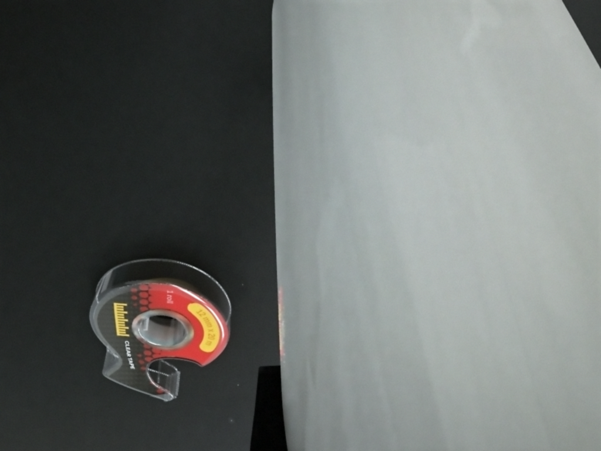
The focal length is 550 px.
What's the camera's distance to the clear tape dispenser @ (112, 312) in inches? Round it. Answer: Approx. 10 in
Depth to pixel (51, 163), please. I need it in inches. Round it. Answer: Approx. 9 in
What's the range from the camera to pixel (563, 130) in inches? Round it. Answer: Approx. 3 in
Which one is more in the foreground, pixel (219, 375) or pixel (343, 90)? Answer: Pixel (343, 90)
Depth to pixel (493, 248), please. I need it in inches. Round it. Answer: Approx. 3 in
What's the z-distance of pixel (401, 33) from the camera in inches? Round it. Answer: Approx. 4 in
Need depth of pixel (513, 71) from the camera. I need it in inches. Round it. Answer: Approx. 4 in
